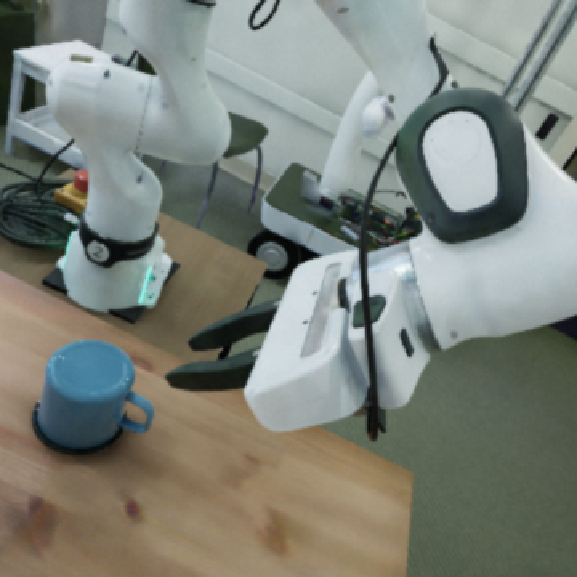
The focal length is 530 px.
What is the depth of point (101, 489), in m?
0.51
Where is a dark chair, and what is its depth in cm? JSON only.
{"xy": [244, 140], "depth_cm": 215.8}
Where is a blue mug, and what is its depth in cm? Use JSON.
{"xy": [90, 412], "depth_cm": 49.2}
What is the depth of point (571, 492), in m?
1.93
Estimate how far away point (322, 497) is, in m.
0.60
